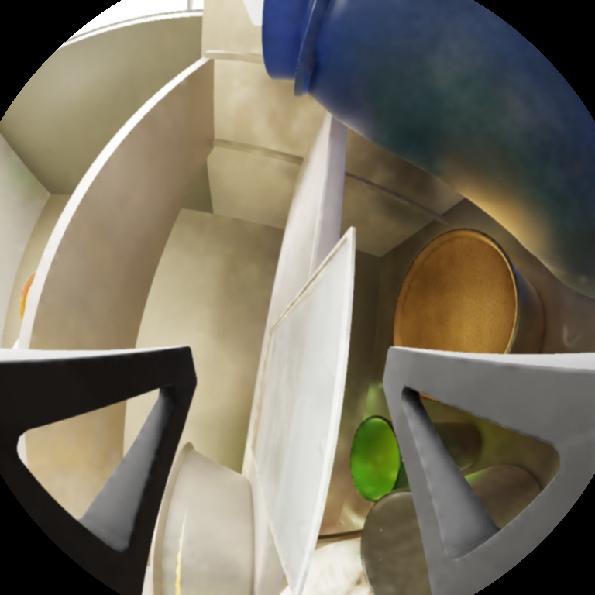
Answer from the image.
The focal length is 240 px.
**Question:** How far back from the lens is the flat metal plate seen at 294,431?
(A) 8 inches
(B) 13 inches
**Answer:** A

**Question:** i need the depth for the surface at 103,208
(A) 13 inches
(B) 24 inches
**Answer:** A

**Question:** Distance of the surface at 122,132 from the lens?
(A) 12 inches
(B) 4 inches
(C) 7 inches
(D) 2 inches
**Answer:** A

**Question:** What is the distance between the camera and the surface at 282,52?
(A) 6 inches
(B) 10 inches
**Answer:** A

**Question:** i need the depth for the surface at 253,522
(A) 11 inches
(B) 21 inches
**Answer:** A

**Question:** Could you estimate how far the surface at 279,543 is from the camera?
(A) 29 inches
(B) 6 inches
(C) 17 inches
(D) 10 inches
**Answer:** B

**Question:** If I'm looking through this camera, how far away is the surface at 180,394? (in inches) No need to be exact.
**Answer:** 2 inches

